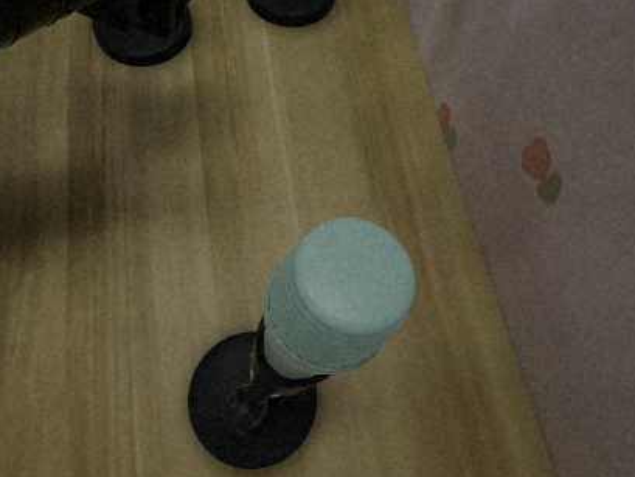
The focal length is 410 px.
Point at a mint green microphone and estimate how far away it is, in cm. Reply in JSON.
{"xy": [343, 266], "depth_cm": 11.6}
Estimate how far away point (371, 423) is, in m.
0.372
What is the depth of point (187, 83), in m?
0.473
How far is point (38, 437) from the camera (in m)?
0.357
